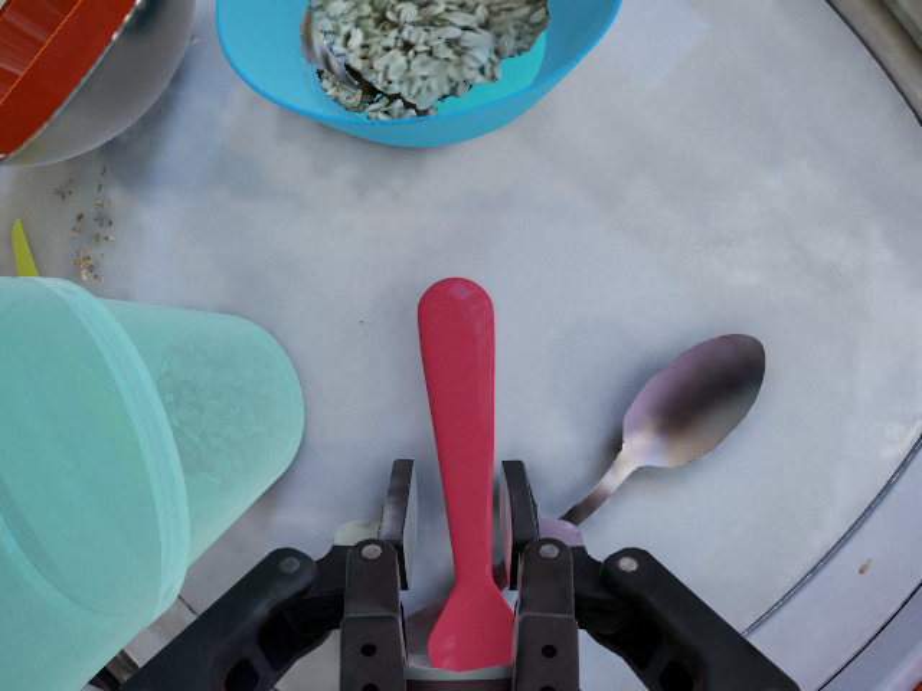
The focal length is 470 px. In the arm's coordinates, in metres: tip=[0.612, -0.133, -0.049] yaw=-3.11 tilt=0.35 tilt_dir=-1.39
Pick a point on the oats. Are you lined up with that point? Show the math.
Oats: pixel (425, 16)
Going straight down, the gripper lands at: (460, 478)
Offset right in the image: about -0.011 m
Offset up in the image: about 0.157 m
Image right, in the arm's axes = (cos(yaw), sin(yaw)) = (cos(-3.11), sin(-3.11)) = (-1.000, -0.032)
Image up, in the arm's axes = (-sin(yaw), cos(yaw)) = (0.032, -1.000)
Move = offset right * image right + offset up * image up = -0.011 * (-1.000, -0.032) + 0.157 * (0.032, -1.000) = (0.016, -0.157) m
Target = tip + move = (0.612, -0.133) + (0.016, -0.157) = (0.628, -0.290) m
Distance to move = sqrt(0.016^2 + (-0.157)^2) = 0.158 m
Lined up (within 0.02 m)? 0.158 >= 0.02, so no
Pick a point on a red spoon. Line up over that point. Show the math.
Red spoon: pixel (447, 349)
Going straight down, the gripper lands at: (460, 478)
Offset right in the image: about -0.003 m
Offset up in the image: about 0.044 m
Image right, in the arm's axes = (cos(yaw), sin(yaw)) = (cos(-3.11), sin(-3.11)) = (-1.000, -0.032)
Image up, in the arm's axes = (-sin(yaw), cos(yaw)) = (0.032, -1.000)
Move = offset right * image right + offset up * image up = -0.003 * (-1.000, -0.032) + 0.044 * (0.032, -1.000) = (0.004, -0.044) m
Target = tip + move = (0.612, -0.133) + (0.004, -0.044) = (0.616, -0.177) m
Distance to move = sqrt(0.004^2 + (-0.044)^2) = 0.044 m
Lined up already (within 0.02 m)? 0.044 >= 0.02, so no
